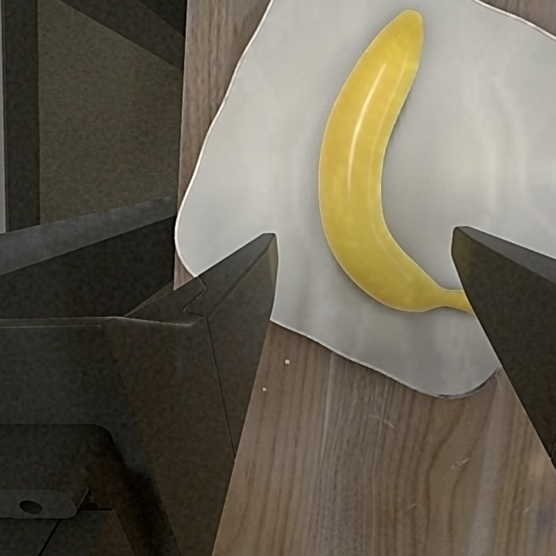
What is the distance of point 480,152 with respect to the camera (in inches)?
7.06

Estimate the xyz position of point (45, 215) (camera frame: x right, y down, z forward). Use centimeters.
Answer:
(-78.5, -24.5, 125.4)

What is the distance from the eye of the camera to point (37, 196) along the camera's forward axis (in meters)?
1.234

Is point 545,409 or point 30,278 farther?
point 30,278

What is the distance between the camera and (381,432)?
257 millimetres

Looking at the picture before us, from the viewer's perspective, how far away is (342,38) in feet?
0.541

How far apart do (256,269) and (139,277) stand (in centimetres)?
60.9

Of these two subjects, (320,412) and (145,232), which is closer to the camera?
(320,412)

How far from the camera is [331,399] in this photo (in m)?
0.255

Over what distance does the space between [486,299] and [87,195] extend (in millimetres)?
1345

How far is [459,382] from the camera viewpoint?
0.692 ft

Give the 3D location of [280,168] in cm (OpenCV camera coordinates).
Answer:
(0.2, -6.9, 20.0)

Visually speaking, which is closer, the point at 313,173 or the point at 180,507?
the point at 180,507

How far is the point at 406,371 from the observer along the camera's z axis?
8.55 inches

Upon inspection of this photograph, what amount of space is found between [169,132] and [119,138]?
0.169 meters

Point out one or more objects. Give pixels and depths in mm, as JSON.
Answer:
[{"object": "yellow banana", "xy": [393, 68], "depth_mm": 145}]

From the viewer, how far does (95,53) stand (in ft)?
3.394

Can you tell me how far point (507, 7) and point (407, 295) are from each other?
0.171 m
